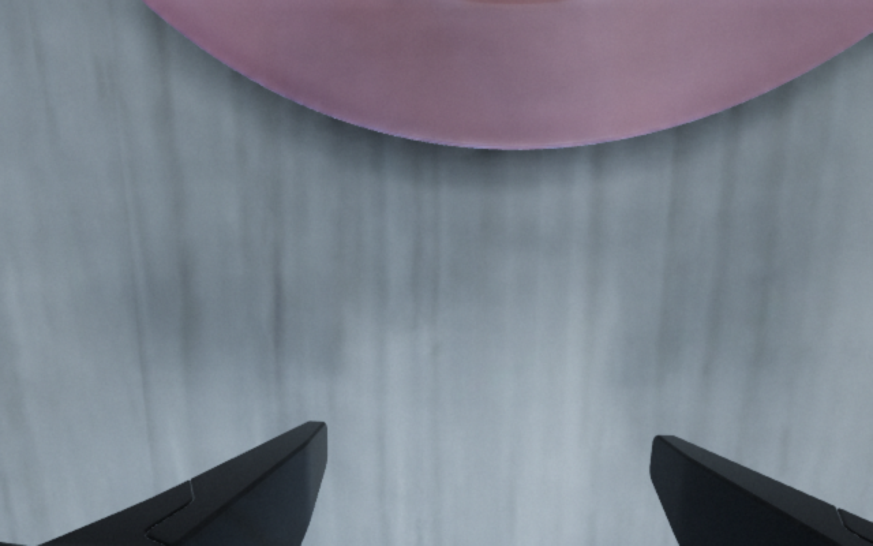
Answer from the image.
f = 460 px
(1) how far do I still have to push forward to be even with pixel <41, 25>
[A] 2.6 centimeters [B] 1.5 centimeters
Solution: [A] 2.6 centimeters
(2) Where does pixel <368, 335> sit, left or right, with respect to the gripper?
[A] left [B] right
Solution: [A] left
(3) Would you say the end effector should go up or down, in its camera view, to point directly at pixel <368, 335>?
[A] down [B] up
Solution: [B] up
(4) L/R offset to pixel <574, 59> from the tips, in cm?
Solution: right: 1.8 centimeters
(5) Identify whether pixel <41, 25> is left or right of the gripper in the image.
[A] left [B] right
Solution: [A] left
